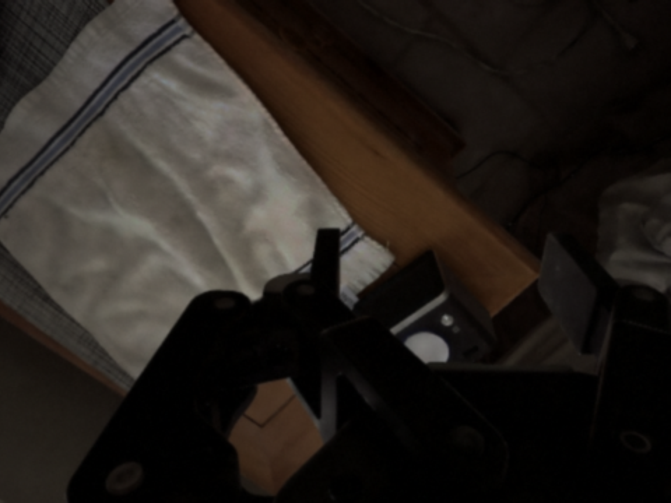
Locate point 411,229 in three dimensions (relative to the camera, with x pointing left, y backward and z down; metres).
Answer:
(-0.069, -0.455, -0.019)

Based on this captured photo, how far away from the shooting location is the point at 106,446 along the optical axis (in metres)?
0.08

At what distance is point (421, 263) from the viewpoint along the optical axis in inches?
17.65

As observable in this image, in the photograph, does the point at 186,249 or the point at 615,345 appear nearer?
the point at 615,345

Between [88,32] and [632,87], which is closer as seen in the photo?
[88,32]

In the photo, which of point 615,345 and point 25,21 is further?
point 25,21

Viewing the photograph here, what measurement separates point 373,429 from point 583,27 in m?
1.03

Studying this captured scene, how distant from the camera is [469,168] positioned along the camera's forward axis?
41.11 inches

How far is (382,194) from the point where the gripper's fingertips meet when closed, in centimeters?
27.8

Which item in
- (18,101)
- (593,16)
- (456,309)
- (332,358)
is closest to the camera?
(332,358)

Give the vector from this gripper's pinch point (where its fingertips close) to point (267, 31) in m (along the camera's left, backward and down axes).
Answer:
(0.090, -0.244, -0.178)

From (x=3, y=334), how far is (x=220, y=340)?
0.67m

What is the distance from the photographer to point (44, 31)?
1.413ft

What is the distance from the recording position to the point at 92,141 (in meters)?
0.45

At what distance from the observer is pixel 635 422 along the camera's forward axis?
77 mm

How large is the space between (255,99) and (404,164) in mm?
135

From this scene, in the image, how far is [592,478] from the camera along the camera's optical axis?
0.248ft

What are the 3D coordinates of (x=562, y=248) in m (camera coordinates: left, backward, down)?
(-0.068, -0.149, -0.001)

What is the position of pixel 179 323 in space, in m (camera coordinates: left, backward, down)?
(0.033, -0.108, 0.015)

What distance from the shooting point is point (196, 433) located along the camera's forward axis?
0.265 feet

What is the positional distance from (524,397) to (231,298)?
0.07 metres

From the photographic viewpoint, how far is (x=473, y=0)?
920mm

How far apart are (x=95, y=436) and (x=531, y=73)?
930 mm

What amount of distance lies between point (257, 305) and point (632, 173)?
777 mm

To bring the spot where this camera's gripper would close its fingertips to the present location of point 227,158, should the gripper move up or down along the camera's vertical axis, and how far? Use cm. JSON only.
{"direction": "up", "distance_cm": 8.0}

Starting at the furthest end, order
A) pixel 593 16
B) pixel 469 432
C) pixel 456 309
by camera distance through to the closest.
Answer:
1. pixel 593 16
2. pixel 456 309
3. pixel 469 432

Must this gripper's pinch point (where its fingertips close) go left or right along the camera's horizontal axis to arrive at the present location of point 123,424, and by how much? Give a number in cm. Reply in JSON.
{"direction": "left", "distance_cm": 6.9}
